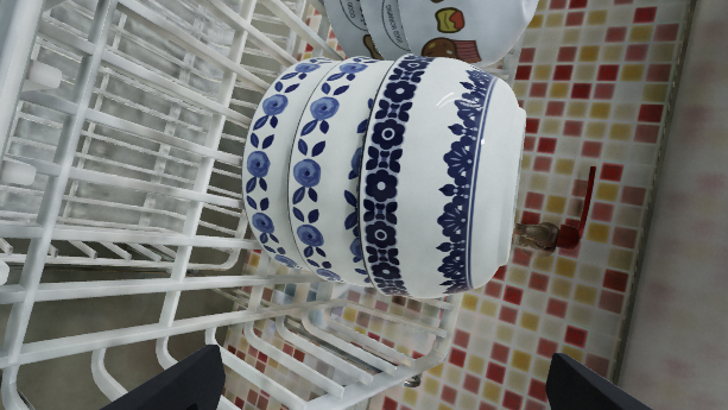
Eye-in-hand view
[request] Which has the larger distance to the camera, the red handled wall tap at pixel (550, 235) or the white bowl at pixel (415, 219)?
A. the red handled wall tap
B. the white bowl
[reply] A. the red handled wall tap
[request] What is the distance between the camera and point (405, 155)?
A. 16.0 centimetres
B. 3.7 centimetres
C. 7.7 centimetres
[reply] A. 16.0 centimetres
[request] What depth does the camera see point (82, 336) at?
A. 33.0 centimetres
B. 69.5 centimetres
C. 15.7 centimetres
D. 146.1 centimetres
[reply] C. 15.7 centimetres
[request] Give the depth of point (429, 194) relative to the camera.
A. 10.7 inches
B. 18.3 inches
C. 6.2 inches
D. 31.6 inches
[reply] C. 6.2 inches
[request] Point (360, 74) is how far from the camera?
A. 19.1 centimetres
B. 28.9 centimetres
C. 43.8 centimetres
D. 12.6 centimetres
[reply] A. 19.1 centimetres
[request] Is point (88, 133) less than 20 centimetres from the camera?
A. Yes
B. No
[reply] B. No
